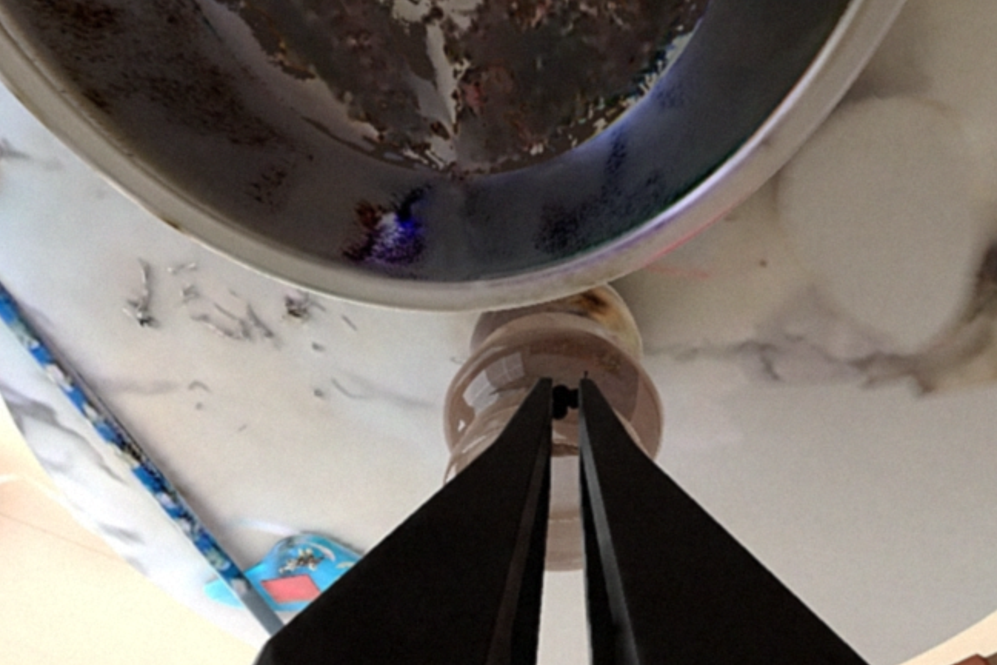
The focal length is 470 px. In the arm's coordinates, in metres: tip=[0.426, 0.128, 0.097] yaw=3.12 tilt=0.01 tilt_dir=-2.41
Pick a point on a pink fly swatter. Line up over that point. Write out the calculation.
Pink fly swatter: pixel (123, 437)
Where the gripper would land: (565, 289)
Gap right in the image ~ -0.278 m
Gap up in the image ~ -0.148 m
Image right, in the arm's axes = (cos(yaw), sin(yaw)) = (cos(3.12), sin(3.12)) = (-1.000, 0.022)
Image up, in the arm's axes = (-sin(yaw), cos(yaw)) = (-0.022, -1.000)
Move = gap right * image right + gap up * image up = -0.278 * (-1.000, 0.022) + (-0.148) * (-0.022, -1.000) = (0.281, 0.142) m
Goal = tip + move = (0.426, 0.128) + (0.281, 0.142) = (0.707, 0.270) m
Length of the move = sqrt(0.281**2 + 0.142**2) = 0.315 m
Already lined up (within 0.02 m)? 0.315 >= 0.02, so no
